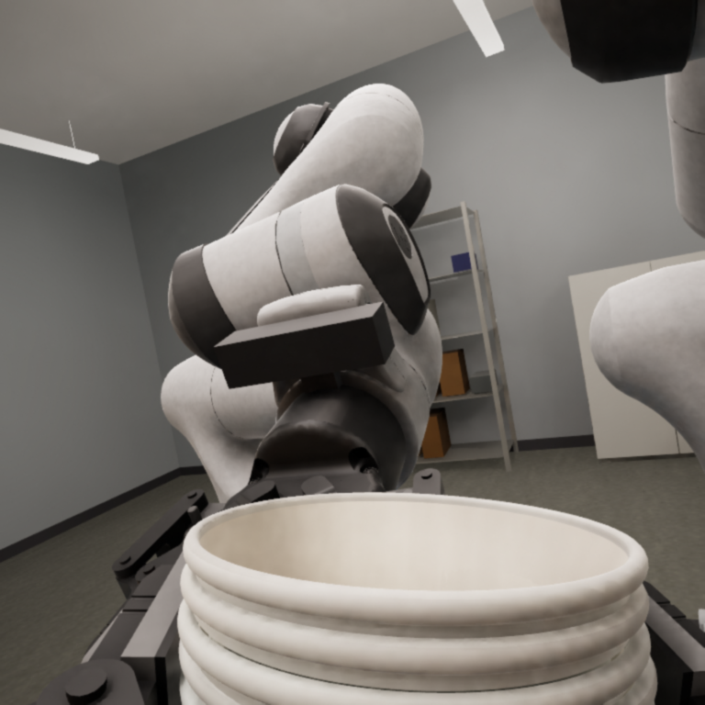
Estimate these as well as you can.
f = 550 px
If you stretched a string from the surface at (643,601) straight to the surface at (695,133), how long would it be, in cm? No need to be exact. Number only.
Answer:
31
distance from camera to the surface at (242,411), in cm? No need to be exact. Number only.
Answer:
57
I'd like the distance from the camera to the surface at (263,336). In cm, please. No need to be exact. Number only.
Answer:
28
